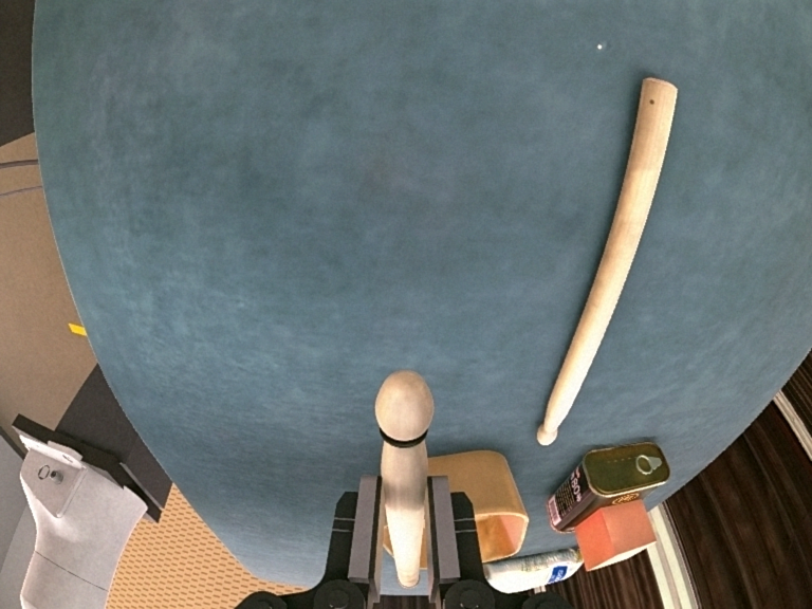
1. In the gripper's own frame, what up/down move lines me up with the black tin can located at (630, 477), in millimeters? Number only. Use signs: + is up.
-139
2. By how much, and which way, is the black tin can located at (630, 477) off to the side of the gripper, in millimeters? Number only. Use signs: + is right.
196
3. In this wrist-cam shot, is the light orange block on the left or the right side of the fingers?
right
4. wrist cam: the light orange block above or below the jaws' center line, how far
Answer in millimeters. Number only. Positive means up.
-189
